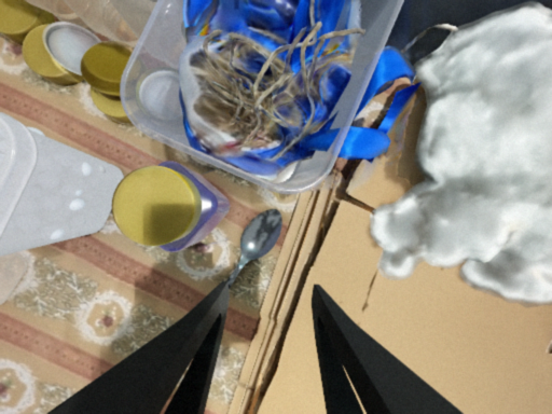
camera to the silver metal spoon located at 268,230 distance pls
Options: 0.218 m | 0.433 m
0.218 m
What's the distance from my viewpoint to the spot at pixel 126,363?
Options: 0.227 m | 0.047 m | 0.103 m | 0.497 m
0.047 m
Which is the more distant of the spot at pixel 280,290 and the spot at pixel 240,160?
Options: the spot at pixel 240,160 | the spot at pixel 280,290
the spot at pixel 280,290
How far is it from the spot at pixel 280,290 over to the silver metal spoon located at 268,230?
Options: 0.036 m | 0.072 m
0.072 m
How much is the distance from the spot at pixel 279,276 to the spot at pixel 447,340?
Options: 0.322 m | 0.208 m | 0.497 m | 0.135 m
0.208 m
For this image, determine the depth of the spot at pixel 426,332.
Options: 0.216 m | 0.419 m
0.216 m
From where this photo was taken, how far away is the spot at pixel 279,276?
Options: 0.129 m | 0.218 m
0.218 m
